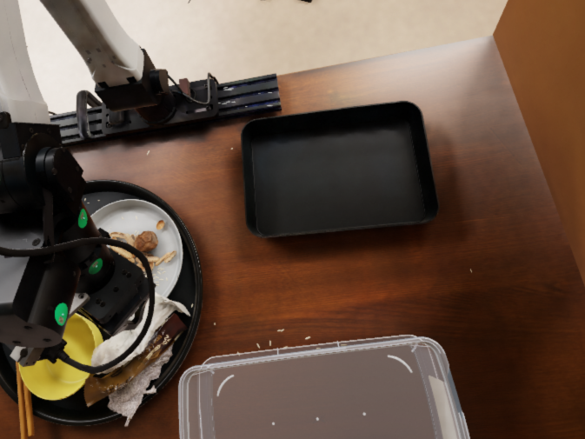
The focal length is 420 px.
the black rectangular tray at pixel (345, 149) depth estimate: 0.662m
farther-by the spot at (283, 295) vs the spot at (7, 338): 0.314m
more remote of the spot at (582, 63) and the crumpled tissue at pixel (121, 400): the crumpled tissue at pixel (121, 400)
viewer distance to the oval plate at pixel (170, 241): 0.647m
